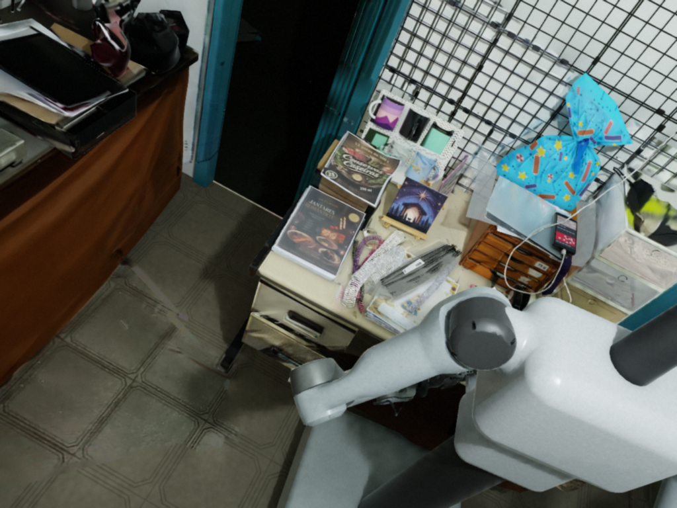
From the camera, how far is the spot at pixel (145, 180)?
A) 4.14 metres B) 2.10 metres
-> B
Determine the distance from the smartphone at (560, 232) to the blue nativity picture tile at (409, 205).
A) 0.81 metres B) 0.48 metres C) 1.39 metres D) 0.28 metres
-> B
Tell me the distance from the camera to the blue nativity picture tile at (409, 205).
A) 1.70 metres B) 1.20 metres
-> A
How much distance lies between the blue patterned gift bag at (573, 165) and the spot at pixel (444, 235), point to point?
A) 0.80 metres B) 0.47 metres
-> B
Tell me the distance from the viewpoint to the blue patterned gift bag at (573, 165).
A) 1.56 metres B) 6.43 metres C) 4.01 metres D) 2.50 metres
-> A
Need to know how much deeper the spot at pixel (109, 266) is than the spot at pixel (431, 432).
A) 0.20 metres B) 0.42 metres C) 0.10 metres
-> B
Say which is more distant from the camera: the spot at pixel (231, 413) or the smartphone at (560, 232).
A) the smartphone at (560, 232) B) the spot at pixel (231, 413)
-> B
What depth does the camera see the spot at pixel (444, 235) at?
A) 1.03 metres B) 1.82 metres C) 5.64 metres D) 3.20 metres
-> B
